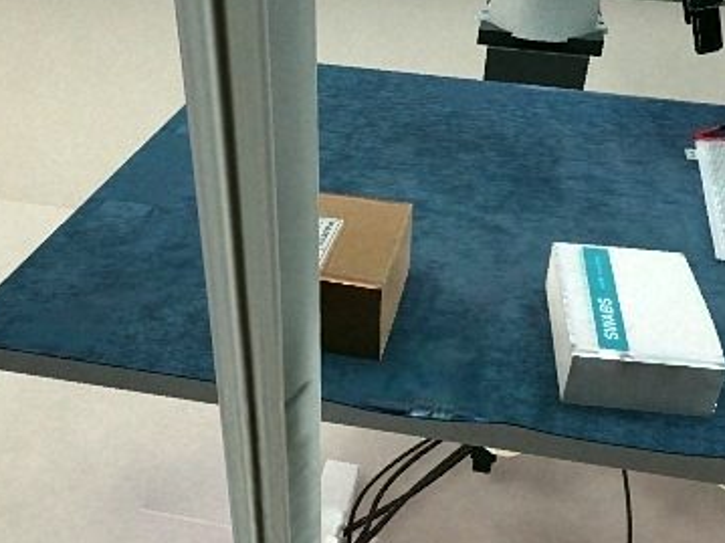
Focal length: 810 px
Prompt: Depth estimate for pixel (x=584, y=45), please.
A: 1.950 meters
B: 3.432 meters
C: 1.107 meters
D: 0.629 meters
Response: C

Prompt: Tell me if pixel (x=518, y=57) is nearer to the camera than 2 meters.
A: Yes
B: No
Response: A

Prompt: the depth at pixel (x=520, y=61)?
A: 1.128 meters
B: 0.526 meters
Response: A

